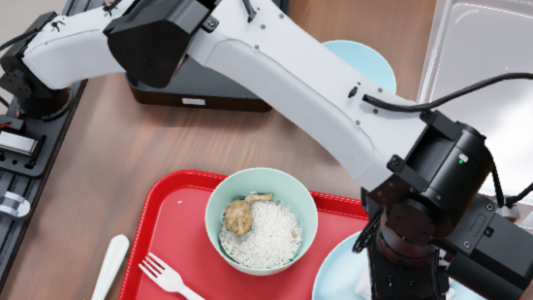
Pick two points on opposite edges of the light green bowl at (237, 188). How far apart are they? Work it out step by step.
Actual span ≈ 11.7 cm
Endpoints: (220, 254), (302, 184)
Span in the image = √((302 − 220)² + (254 − 184)²) = 108 px
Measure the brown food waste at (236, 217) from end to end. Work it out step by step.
Actual span ≈ 3.1 cm
Endpoints: (224, 219), (252, 215)
Span in the image = √((252 − 224)² + (219 − 215)²) = 28 px
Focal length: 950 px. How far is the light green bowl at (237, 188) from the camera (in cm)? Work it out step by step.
Distance from the camera = focal length × actual span / span in the image = 950 × 11.7 / 108 = 102.9 cm
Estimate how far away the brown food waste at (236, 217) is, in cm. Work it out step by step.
Distance from the camera = focal length × actual span / span in the image = 950 × 3.1 / 28 = 105.2 cm
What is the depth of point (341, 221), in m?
1.06
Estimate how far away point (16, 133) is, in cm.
108.8
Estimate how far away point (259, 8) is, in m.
0.71
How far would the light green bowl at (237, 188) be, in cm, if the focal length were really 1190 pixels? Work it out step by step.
Distance from the camera = focal length × actual span / span in the image = 1190 × 11.7 / 108 = 128.9 cm
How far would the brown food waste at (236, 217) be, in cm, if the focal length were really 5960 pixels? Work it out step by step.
Distance from the camera = focal length × actual span / span in the image = 5960 × 3.1 / 28 = 659.9 cm
